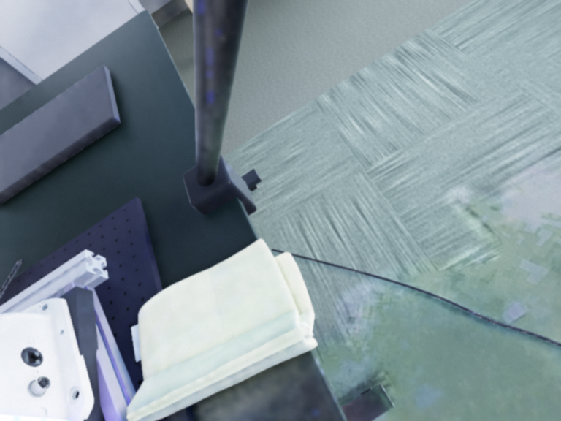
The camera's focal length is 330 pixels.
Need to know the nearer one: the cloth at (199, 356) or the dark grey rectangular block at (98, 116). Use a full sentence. From the camera's viewpoint, the closer of the cloth at (199, 356) and the dark grey rectangular block at (98, 116) is the cloth.
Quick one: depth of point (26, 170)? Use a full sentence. From where the picture was taken, point (26, 170) is about 28.1 inches away.
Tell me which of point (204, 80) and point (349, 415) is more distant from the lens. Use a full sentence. Comparing point (204, 80) with point (349, 415), the object at greater depth is point (349, 415).
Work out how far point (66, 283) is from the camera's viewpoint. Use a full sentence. In camera coordinates, point (66, 283) has a depth of 18.1 inches.
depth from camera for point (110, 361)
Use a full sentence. Point (110, 361) lies at roughly 15.9 inches from the camera.
